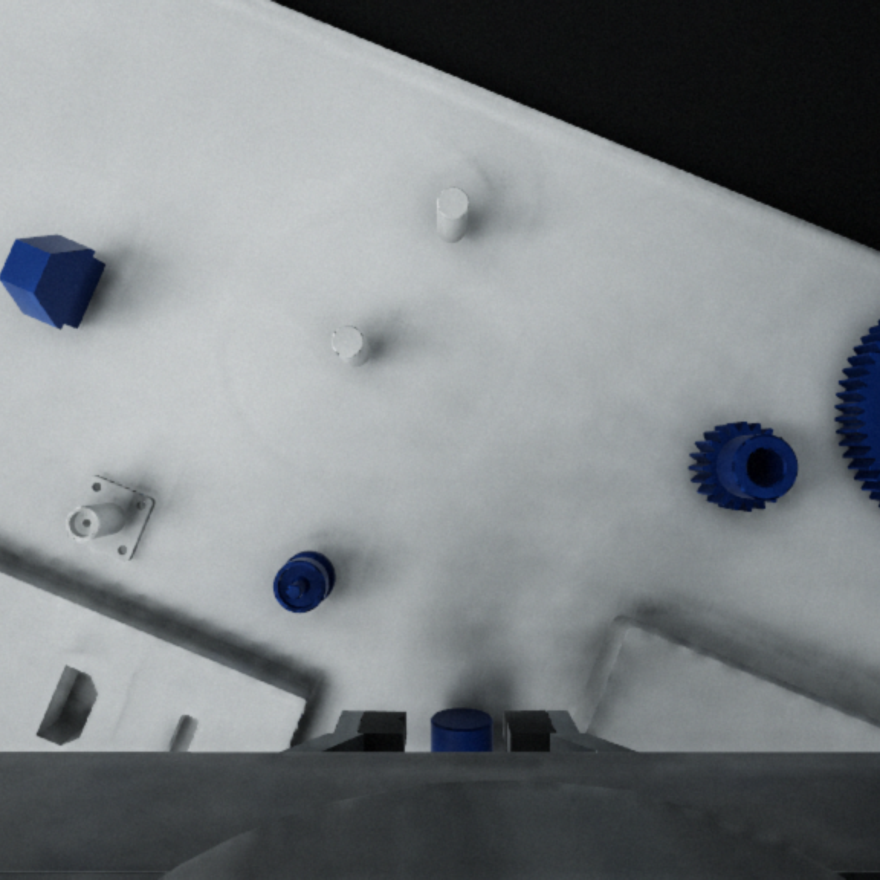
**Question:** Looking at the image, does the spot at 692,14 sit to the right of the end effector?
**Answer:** yes

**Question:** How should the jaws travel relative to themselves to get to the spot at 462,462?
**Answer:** right: 0.2 centimeters, up: 6.4 centimeters, forward: 1.9 centimeters

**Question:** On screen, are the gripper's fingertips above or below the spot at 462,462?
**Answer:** below

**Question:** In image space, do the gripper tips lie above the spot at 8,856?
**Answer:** yes

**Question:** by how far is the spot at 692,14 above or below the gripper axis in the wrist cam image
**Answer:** up: 18.6 centimeters

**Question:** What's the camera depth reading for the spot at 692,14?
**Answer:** 20.2 centimeters

